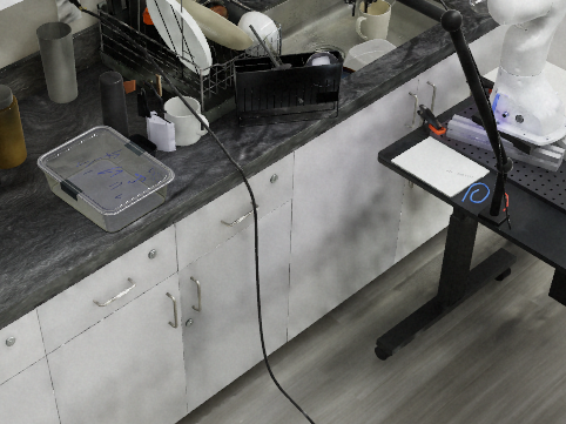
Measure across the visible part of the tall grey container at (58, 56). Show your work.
Physical size ~ 19.9 cm
Opposite edges: (52, 22), (64, 103)
Size in the image = sqrt((64 - 52)**2 + (103 - 22)**2) = 82 px
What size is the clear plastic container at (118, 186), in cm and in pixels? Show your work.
Physical size ~ 27.1 cm
Opposite edges: (61, 144), (152, 210)
Size in the image = sqrt((152 - 61)**2 + (210 - 144)**2) = 112 px
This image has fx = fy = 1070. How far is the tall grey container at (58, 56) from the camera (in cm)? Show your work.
Depth = focal length * physical size / size in the image = 1070 * 19.9 / 82 = 259.7 cm
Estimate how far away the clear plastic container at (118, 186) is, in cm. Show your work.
Depth = focal length * physical size / size in the image = 1070 * 27.1 / 112 = 258.9 cm
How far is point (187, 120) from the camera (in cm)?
254.6
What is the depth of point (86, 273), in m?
2.349
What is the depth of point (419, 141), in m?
2.809
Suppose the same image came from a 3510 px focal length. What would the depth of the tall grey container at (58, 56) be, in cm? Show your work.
Depth = focal length * physical size / size in the image = 3510 * 19.9 / 82 = 851.8 cm
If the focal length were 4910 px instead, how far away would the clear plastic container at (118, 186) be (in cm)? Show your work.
Depth = focal length * physical size / size in the image = 4910 * 27.1 / 112 = 1188.0 cm
